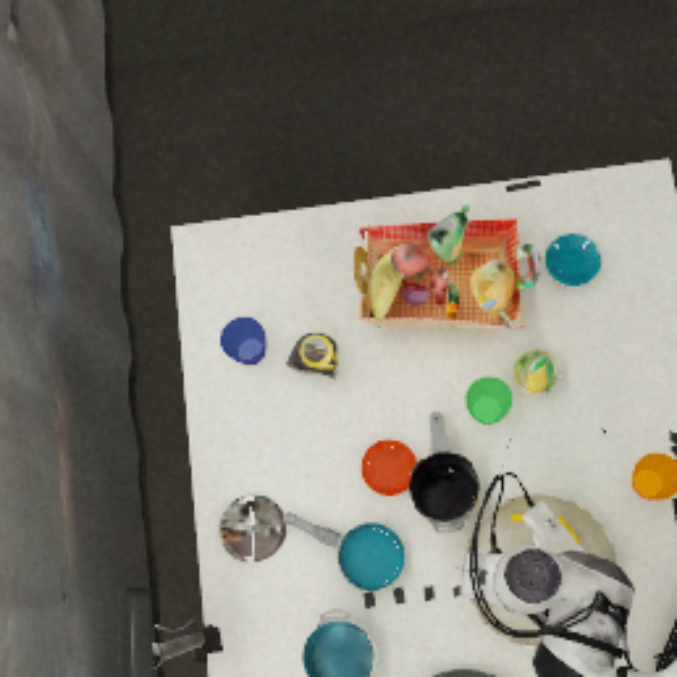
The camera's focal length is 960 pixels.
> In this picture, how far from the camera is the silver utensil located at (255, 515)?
1.62 m or so.
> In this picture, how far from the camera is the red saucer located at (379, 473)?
1.63 m from the camera.
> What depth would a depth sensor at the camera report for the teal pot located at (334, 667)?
1.54 m from the camera.
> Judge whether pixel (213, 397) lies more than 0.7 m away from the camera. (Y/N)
Y.
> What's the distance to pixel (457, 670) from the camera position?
Its depth is about 1.49 m.
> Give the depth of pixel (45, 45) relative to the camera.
Pixel (45, 45) sits about 2.23 m away.
